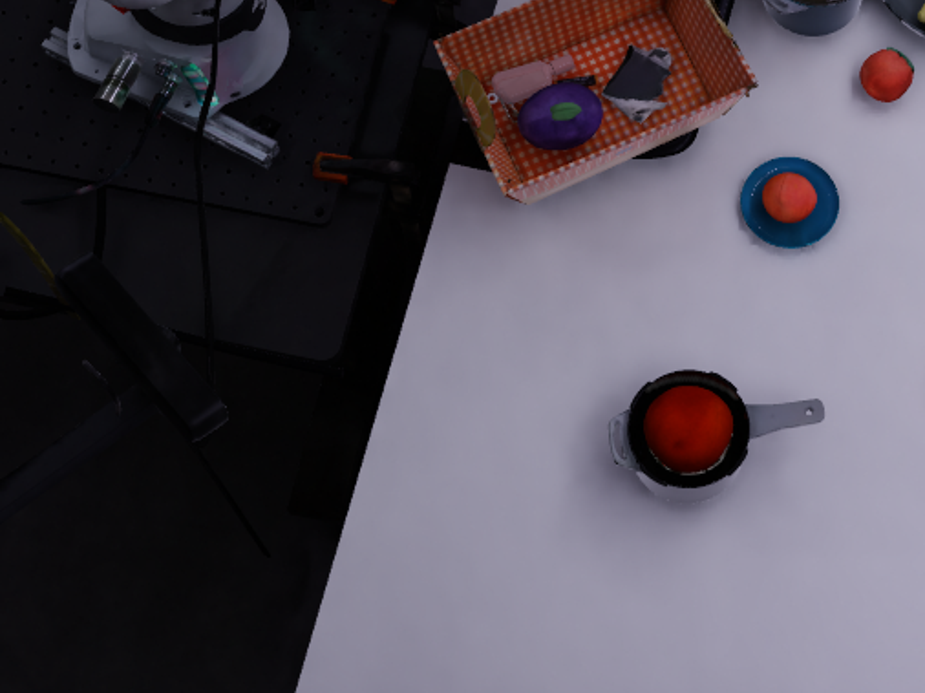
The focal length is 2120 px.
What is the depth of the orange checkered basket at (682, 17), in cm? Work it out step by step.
Actual size: about 26.8 cm
Edges: (470, 125), (720, 12)
Apparent size = sqrt((720 - 470)^2 + (125 - 12)^2) = 274 px
Distance from the camera = focal length * actual size / apparent size = 2120 * 26.8 / 274 = 207.4 cm
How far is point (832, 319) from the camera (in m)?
2.095
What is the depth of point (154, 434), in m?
2.817
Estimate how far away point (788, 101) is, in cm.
218.5
